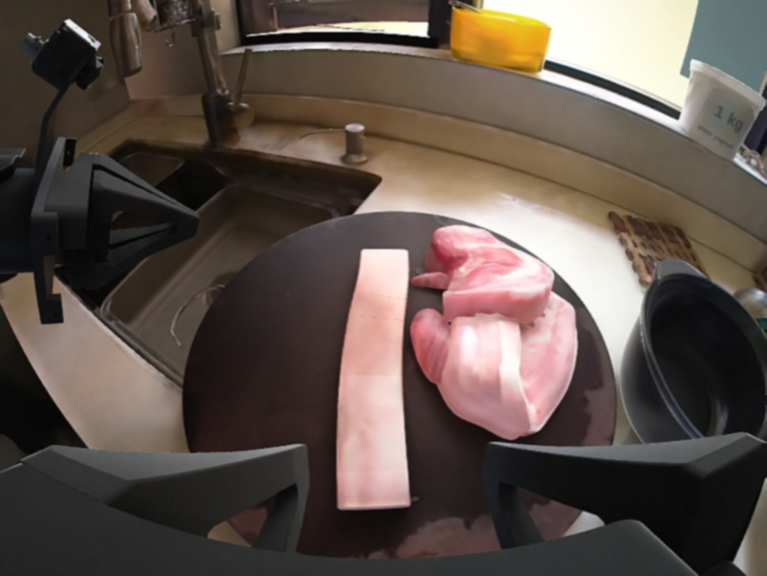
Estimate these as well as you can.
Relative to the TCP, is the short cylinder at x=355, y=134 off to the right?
No
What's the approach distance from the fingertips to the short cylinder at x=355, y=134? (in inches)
14.1 in
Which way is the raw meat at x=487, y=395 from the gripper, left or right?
Right
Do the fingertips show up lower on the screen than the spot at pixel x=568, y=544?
No
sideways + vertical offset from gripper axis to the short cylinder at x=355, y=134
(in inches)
Left by 1.7 in, up by 10.4 in
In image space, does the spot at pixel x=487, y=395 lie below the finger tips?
No
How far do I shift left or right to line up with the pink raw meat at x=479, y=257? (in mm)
Right by 71 mm
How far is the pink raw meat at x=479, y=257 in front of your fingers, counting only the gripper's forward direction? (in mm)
169 mm
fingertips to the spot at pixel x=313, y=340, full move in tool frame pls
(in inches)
Left by 2.2 in, up by 0.6 in, forward by 6.0 in
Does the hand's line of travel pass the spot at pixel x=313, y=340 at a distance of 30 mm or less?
No
